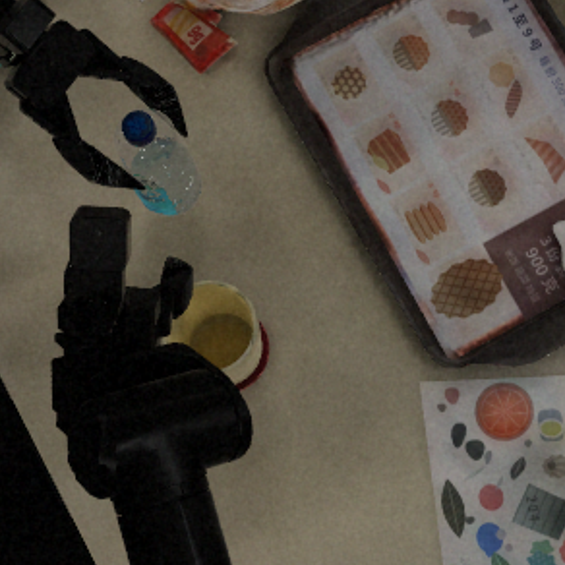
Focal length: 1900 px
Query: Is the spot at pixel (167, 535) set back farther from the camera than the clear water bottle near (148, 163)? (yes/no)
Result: No.
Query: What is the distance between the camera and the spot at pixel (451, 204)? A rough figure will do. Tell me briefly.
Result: The camera is 6ft from the spot at pixel (451, 204).
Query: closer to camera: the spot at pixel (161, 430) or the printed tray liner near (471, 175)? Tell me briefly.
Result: The spot at pixel (161, 430), it seems.
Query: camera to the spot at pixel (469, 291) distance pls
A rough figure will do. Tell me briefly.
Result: It's about 6ft away.
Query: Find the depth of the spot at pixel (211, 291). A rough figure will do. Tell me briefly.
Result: Roughly 6ft from the viewpoint.
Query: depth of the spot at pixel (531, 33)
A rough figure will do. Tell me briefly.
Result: It's 6ft away.
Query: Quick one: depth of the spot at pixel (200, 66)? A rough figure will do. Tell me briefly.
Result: The depth is 7ft.
